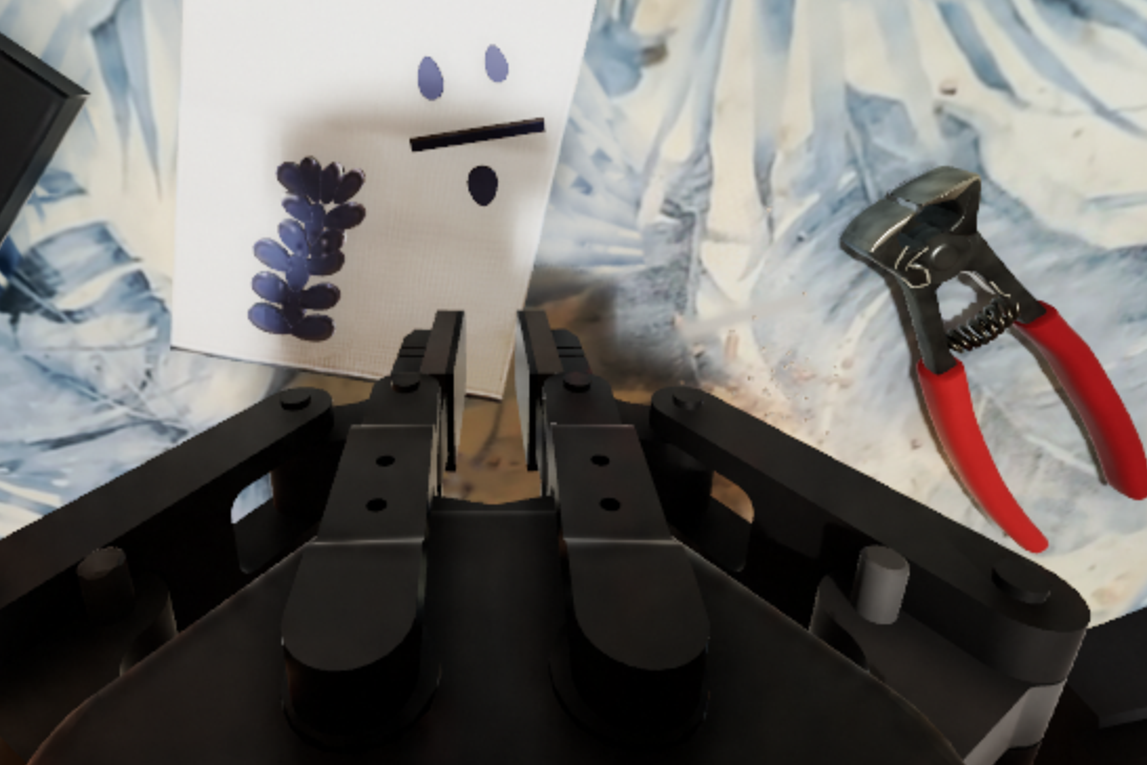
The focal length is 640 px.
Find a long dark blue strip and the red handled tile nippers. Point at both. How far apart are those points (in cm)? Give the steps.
Long dark blue strip: pixel (501, 133), depth ≈ 24.4 cm
Red handled tile nippers: pixel (919, 257), depth ≈ 24.9 cm
Difference in the image plane ≈ 16.9 cm
Depth difference = 24.9 − 24.4 = 0.5 cm
Straight-line distance = √(difference in the image plane² + depth difference²) = √(16.9² + 0.5²) = 16.9 cm
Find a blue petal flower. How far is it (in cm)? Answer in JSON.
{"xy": [272, 286], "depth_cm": 26.4}
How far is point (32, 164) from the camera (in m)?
0.240
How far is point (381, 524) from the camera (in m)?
0.073
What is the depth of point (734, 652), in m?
0.064
